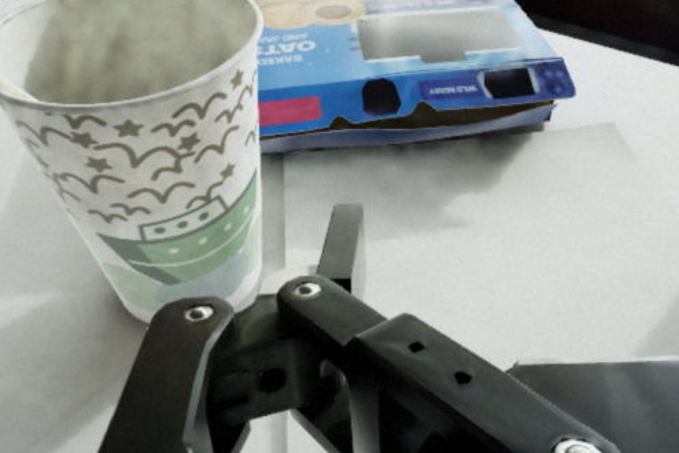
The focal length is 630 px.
The blue snack box at 413,21, relative to the gripper: left side or right side?
a) left
b) right
a) left
I need to know whether the spot at 88,181 is less than 30 cm from the hand's fingertips.
a) No
b) Yes
b) Yes
how far to the wooden stirrer at 2,81 from gripper tips in each direction
a) left 14.3 cm / down 3.3 cm / forward 1.4 cm
b) right 14.3 cm / down 3.3 cm / forward 1.4 cm
c) right 14.3 cm / up 3.3 cm / forward 1.4 cm
d) left 14.3 cm / up 3.3 cm / forward 1.4 cm
d) left 14.3 cm / up 3.3 cm / forward 1.4 cm
Are my finger tips less than 5 cm off from the paper coffee cup at 128,155?
a) No
b) Yes
a) No
Teleop question: on the wrist feed, do I drive up or down to aim at the blue snack box at 413,21?
a) down
b) up
b) up
Report the distance the blue snack box at 413,21 lies ahead of the fingertips along the gripper's heading.
a) 21.5 cm
b) 32.5 cm
a) 21.5 cm
Q: fingertip offset to the spot at 205,96 in gripper frame?
a) right 9.1 cm / down 2.6 cm / forward 2.4 cm
b) left 9.1 cm / up 2.6 cm / forward 2.4 cm
c) right 9.1 cm / up 2.6 cm / forward 2.4 cm
d) left 9.1 cm / down 2.6 cm / forward 2.4 cm
b) left 9.1 cm / up 2.6 cm / forward 2.4 cm
